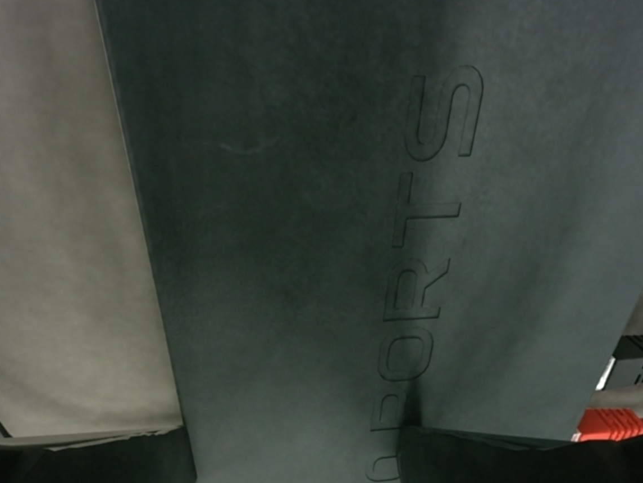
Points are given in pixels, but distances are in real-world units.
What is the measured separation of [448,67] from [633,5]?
2.8cm

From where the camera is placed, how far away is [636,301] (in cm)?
9.1

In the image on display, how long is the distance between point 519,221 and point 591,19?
1.27 inches

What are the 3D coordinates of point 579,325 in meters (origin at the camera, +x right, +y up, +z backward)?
(0.056, -0.018, -0.092)

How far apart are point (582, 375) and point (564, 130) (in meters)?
0.062

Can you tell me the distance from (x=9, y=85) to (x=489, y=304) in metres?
0.104

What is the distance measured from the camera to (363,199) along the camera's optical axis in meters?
0.071

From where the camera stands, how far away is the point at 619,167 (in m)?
0.075

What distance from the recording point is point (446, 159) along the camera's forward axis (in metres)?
0.069

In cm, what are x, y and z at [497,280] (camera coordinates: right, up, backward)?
(3.5, -0.8, -8.3)

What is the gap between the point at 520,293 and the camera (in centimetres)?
8.5

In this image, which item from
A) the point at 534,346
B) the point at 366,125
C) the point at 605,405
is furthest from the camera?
the point at 605,405

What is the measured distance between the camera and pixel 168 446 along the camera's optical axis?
8.0 centimetres

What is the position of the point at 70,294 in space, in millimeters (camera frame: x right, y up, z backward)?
(-63, -13, -102)

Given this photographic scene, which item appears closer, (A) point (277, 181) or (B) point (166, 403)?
(A) point (277, 181)

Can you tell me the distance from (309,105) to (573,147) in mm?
45

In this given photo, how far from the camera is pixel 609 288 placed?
0.088 meters

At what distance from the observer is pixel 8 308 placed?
0.333ft

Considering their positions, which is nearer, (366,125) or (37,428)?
(366,125)

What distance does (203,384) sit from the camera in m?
0.086

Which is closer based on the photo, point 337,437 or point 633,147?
point 633,147

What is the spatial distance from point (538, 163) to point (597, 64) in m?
0.016

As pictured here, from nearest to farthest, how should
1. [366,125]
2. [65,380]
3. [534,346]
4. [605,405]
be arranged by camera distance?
[366,125], [534,346], [65,380], [605,405]
